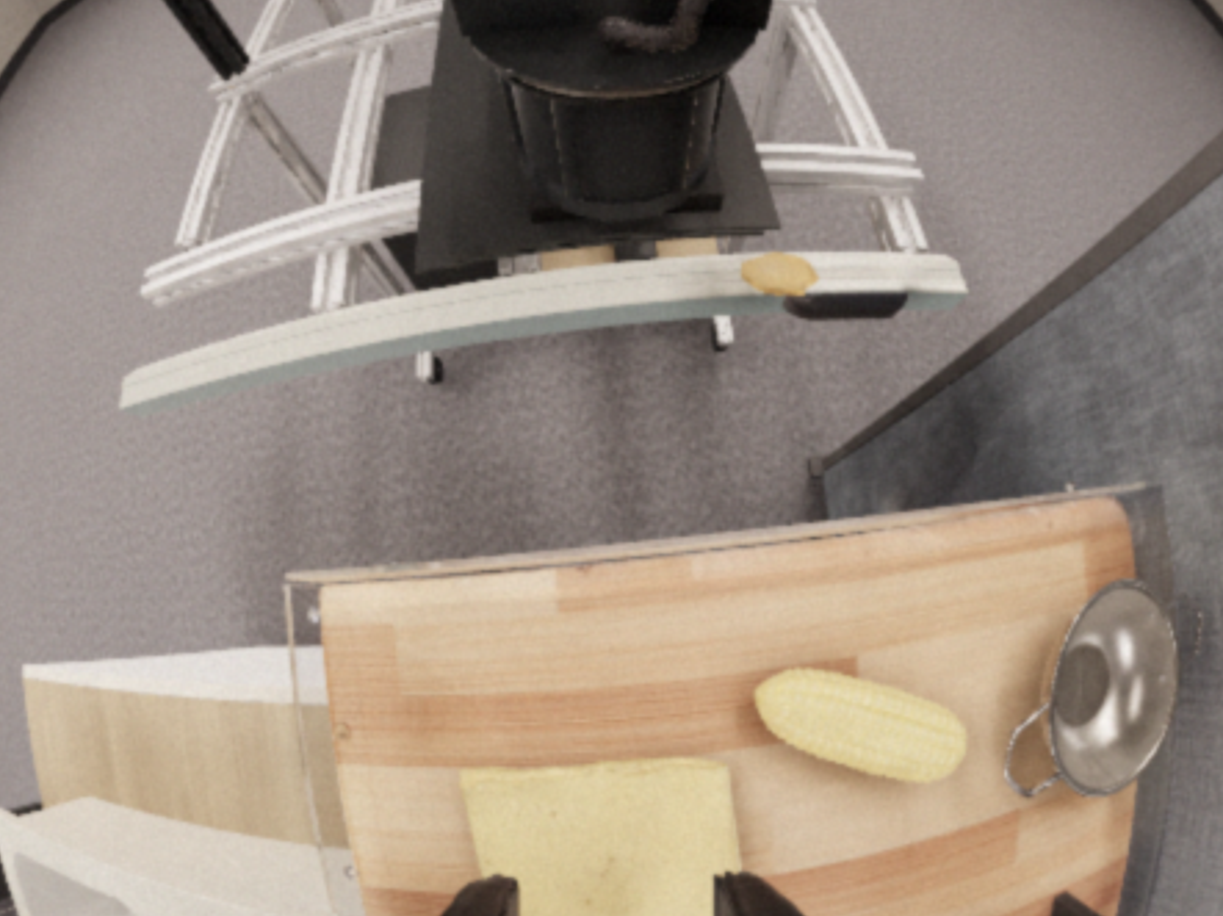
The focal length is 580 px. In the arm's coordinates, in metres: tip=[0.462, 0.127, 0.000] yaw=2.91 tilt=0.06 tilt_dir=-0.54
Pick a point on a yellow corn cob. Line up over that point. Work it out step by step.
Yellow corn cob: pixel (889, 743)
Spot straight below the gripper: (622, 804)
Error right in the image ≈ 0.095 m
Error up in the image ≈ 0.027 m
Image right, in the arm's axes = (cos(yaw), sin(yaw)) = (cos(2.91), sin(2.91)) = (-0.973, 0.230)
Image up, in the arm's axes = (-sin(yaw), cos(yaw)) = (-0.230, -0.973)
Move = error right × image right + error up × image up = 0.095 × (-0.973, 0.230) + 0.027 × (-0.230, -0.973) = (-0.099, -0.004) m
New position = tip + move = (0.462, 0.127) + (-0.099, -0.004) = (0.363, 0.123) m
Length of the move = √((-0.099)² + (-0.004)²) = 0.099 m
Lined up already (within 0.02 m)? 0.099 ≥ 0.02, so no
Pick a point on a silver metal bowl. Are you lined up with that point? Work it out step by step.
Silver metal bowl: pixel (1083, 718)
Spot straight below the gripper: (622, 804)
Error right in the image ≈ 0.224 m
Error up in the image ≈ 0.012 m
Image right, in the arm's axes = (cos(yaw), sin(yaw)) = (cos(2.91), sin(2.91)) = (-0.973, 0.230)
Image up, in the arm's axes = (-sin(yaw), cos(yaw)) = (-0.230, -0.973)
Move = error right × image right + error up × image up = 0.224 × (-0.973, 0.230) + 0.012 × (-0.230, -0.973) = (-0.221, 0.040) m
New position = tip + move = (0.462, 0.127) + (-0.221, 0.040) = (0.241, 0.167) m
Length of the move = √((-0.221)² + 0.040²) = 0.225 m
Lined up (within 0.02 m)? 0.225 ≥ 0.02, so no
